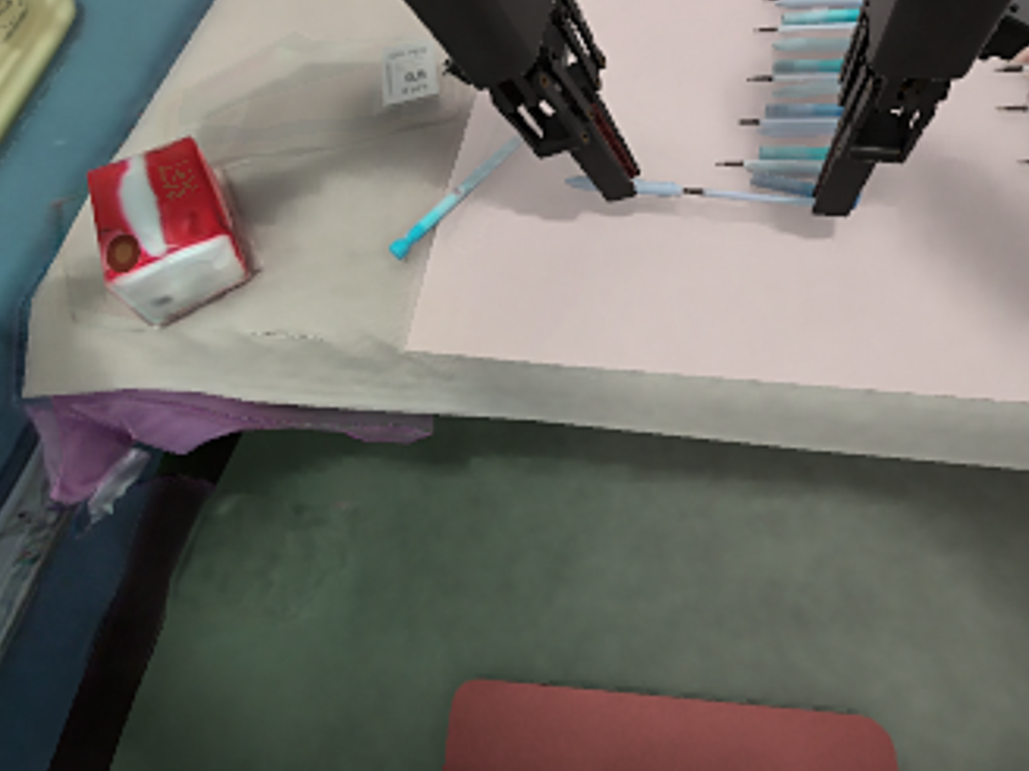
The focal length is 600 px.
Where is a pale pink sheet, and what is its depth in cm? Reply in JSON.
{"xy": [952, 214], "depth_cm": 42.5}
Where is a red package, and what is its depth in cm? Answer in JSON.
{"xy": [158, 277], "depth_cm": 42.4}
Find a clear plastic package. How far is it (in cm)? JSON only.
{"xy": [290, 104], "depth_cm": 52.7}
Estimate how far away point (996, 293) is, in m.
0.39
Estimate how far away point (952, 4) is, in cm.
23.9
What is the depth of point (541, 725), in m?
0.67
